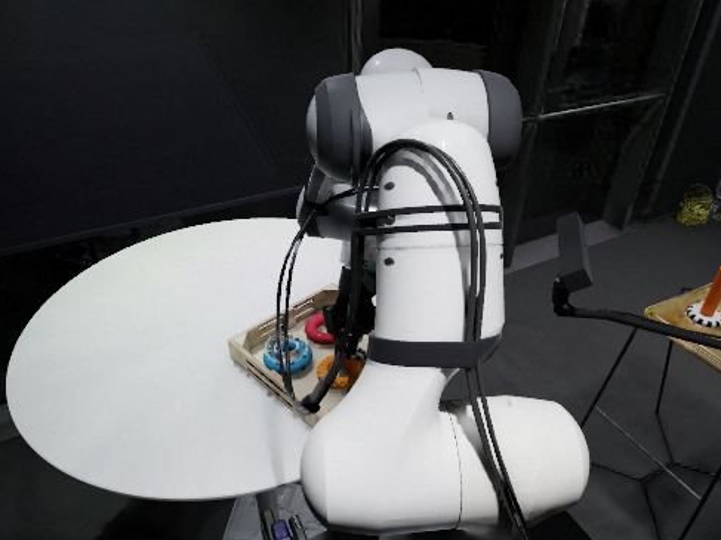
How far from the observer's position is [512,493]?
0.425 metres

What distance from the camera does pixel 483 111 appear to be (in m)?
0.514

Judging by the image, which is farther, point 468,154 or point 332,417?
point 332,417

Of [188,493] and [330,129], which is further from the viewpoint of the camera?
[188,493]

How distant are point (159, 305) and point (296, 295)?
31.3 cm

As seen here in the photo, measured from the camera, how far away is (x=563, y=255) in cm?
75.8

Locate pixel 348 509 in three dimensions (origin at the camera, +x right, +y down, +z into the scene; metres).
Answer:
(-0.009, 0.190, 0.432)

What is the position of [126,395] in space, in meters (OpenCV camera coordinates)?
(-0.439, 0.236, 1.039)

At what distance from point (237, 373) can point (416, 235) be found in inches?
29.57

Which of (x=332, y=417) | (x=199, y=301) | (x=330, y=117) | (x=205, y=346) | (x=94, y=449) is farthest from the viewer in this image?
(x=199, y=301)

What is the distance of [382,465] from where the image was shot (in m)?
0.428

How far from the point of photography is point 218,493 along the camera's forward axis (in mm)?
864

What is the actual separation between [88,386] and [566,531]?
88.7 centimetres

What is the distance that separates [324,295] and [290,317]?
0.327ft

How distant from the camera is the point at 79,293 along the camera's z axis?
1311 mm

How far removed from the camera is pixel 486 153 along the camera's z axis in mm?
447

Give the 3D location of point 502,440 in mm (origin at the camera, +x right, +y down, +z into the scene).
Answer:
(117, 140, 446)

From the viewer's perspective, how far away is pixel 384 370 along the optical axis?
1.465 ft

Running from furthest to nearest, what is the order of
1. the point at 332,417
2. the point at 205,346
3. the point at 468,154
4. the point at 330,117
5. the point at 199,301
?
the point at 199,301
the point at 205,346
the point at 330,117
the point at 332,417
the point at 468,154

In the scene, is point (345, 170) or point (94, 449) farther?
point (94, 449)

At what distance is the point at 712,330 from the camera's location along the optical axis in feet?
5.507

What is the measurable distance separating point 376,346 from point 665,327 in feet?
1.827

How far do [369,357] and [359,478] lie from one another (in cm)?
9.8
